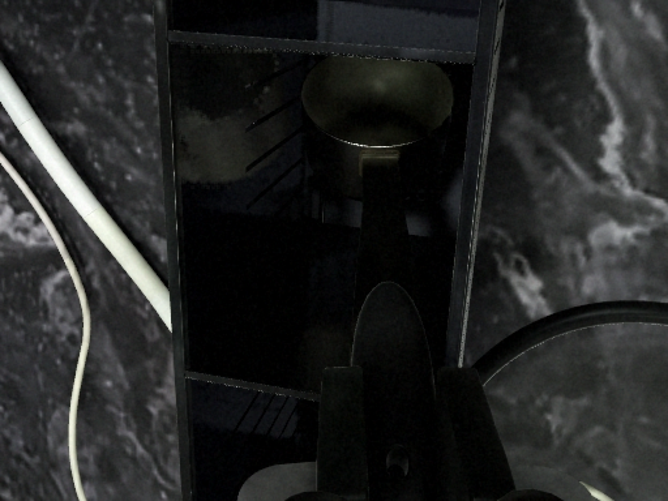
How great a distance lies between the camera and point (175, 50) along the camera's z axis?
0.139 m

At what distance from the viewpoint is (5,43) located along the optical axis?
0.274m

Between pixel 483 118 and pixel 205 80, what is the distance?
60 millimetres

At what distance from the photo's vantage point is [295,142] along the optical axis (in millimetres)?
222

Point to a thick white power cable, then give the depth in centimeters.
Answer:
[161,292], 28.7 centimeters

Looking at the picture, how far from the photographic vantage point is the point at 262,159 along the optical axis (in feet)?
0.642

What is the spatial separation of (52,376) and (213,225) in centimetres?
19.7

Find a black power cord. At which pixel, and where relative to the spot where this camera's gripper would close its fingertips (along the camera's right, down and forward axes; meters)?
[539,333], offset (0.051, -0.005, 0.086)

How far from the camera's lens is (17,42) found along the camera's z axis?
27.3 cm

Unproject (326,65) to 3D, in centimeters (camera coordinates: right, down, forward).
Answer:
(-0.2, -5.3, 21.4)

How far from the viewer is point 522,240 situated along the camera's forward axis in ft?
0.812

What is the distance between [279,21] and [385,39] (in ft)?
0.110

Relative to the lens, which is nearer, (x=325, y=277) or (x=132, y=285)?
(x=325, y=277)

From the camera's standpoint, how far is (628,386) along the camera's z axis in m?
0.256

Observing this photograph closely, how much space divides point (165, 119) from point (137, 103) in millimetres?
135

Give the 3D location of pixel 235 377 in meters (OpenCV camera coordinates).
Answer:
(-0.021, 0.027, 0.161)

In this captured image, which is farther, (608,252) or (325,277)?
(608,252)

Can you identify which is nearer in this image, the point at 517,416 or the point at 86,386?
the point at 517,416

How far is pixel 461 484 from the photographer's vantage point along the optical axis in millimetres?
112
